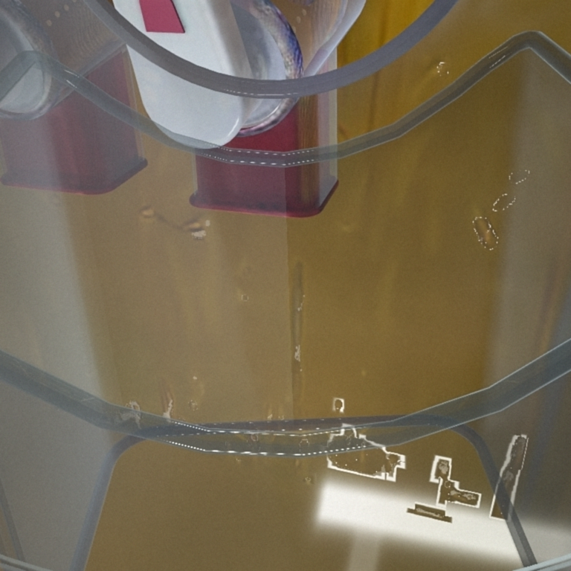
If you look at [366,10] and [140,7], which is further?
[366,10]

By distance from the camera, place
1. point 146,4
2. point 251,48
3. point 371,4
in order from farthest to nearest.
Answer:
point 371,4
point 251,48
point 146,4

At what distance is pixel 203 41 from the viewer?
0.217 m

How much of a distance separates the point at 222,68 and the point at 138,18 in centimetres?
3.2

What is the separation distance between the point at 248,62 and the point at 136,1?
0.045 m

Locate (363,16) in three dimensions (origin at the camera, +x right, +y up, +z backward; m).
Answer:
(0.042, 0.144, -0.346)

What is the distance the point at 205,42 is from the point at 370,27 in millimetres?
160

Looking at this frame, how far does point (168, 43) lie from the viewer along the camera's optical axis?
0.725 feet

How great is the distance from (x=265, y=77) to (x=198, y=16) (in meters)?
0.048

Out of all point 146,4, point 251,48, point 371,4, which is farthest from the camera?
point 371,4

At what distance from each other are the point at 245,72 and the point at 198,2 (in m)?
0.035

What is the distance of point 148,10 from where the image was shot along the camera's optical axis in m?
0.210

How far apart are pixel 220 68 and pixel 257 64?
2.6 cm

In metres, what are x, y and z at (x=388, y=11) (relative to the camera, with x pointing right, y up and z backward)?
(0.054, 0.144, -0.341)

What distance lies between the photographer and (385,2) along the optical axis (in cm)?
33.9

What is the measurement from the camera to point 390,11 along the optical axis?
34.0cm

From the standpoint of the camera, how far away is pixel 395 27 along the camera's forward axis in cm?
34.3

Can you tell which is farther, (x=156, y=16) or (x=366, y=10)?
(x=366, y=10)

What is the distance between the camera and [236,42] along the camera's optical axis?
0.226 metres

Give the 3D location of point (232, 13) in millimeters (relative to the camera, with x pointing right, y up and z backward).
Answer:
(-18, 93, -221)

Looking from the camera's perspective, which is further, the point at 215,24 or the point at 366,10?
the point at 366,10

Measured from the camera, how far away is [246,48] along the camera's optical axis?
9.50 inches

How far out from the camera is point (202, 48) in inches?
8.63
